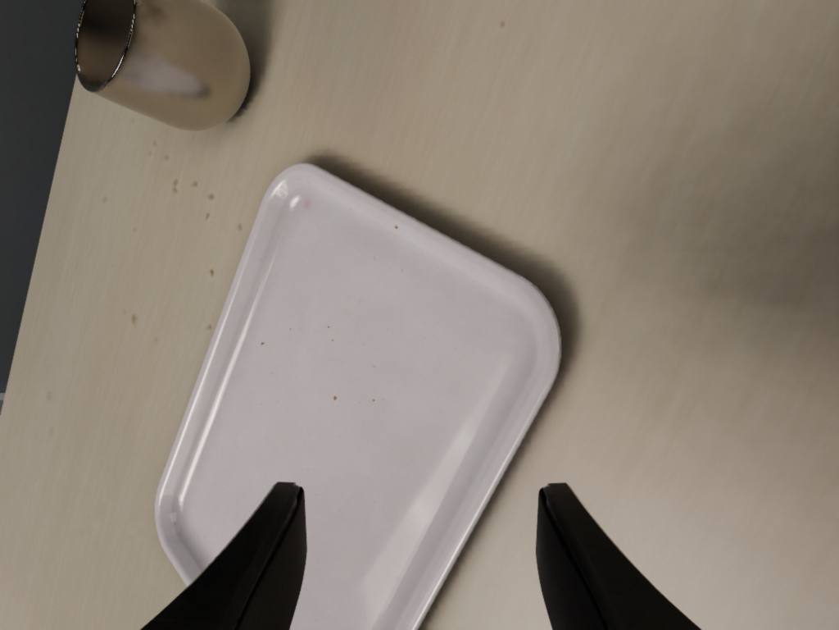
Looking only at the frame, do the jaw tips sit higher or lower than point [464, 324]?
lower

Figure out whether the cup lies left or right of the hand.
left

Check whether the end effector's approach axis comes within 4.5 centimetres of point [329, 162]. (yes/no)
no

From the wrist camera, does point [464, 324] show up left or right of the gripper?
right

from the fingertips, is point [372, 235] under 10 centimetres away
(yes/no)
no

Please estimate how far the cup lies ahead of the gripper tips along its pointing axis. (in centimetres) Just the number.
20.9

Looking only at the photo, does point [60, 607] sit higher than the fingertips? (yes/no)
no

